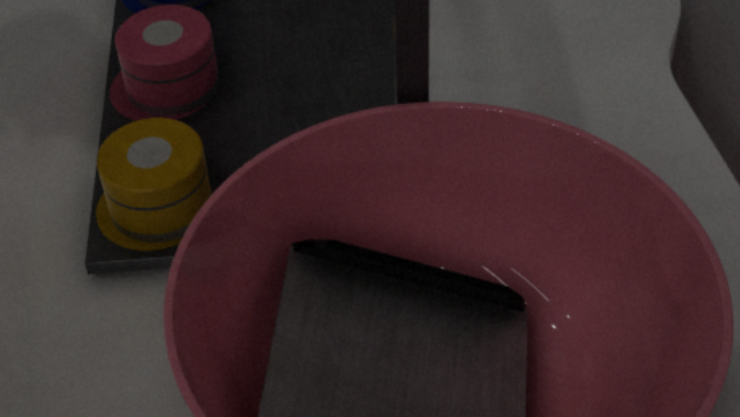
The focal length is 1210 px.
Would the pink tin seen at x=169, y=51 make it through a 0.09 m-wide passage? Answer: yes
